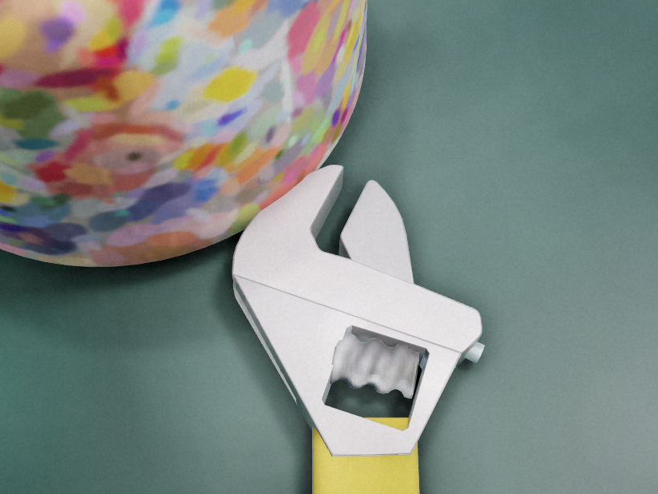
(1) Where along the depth axis is the yellow adjustable wrench at 333,300, counting from the camera? Measure in mm. Return JSON.
Solution: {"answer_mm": 162}
(2) Along the viewing direction, how far away is the surface at 623,129? Measure in mm. Return JSON.
Solution: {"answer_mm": 193}
(3) Length of the straight line joining the surface at 66,65 and the surface at 623,129? Measure in mm. Return JSON.
Solution: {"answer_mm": 135}
(4) Between the surface at 282,185 and the surface at 358,105, which is further from where the shot was taken? Return JSON.
Solution: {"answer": "surface at 358,105"}
